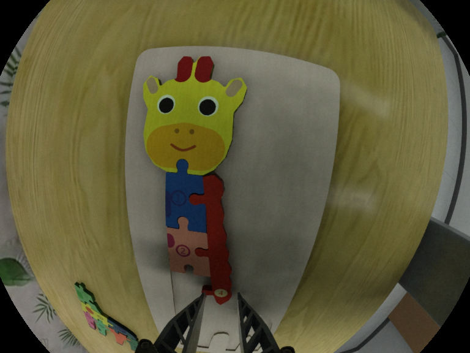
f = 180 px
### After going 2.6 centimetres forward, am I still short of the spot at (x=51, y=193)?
No.

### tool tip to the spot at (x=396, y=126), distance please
I'd put it at 19.4 centimetres.

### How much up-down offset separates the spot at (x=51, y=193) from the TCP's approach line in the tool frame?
Move 6.3 centimetres up.

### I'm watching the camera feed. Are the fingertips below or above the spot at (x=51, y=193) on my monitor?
The fingertips appear below the spot at (x=51, y=193) in the camera image.

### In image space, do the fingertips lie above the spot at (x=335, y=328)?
Yes.

